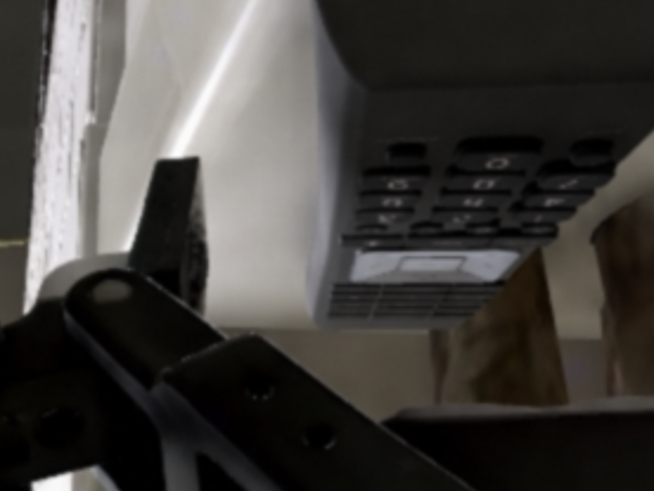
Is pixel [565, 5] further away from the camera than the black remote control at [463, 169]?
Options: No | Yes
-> No
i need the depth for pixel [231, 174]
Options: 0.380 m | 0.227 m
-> 0.227 m
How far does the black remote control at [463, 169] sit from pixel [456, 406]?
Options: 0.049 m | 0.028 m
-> 0.049 m
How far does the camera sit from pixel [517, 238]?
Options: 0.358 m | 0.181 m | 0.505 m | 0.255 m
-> 0.181 m
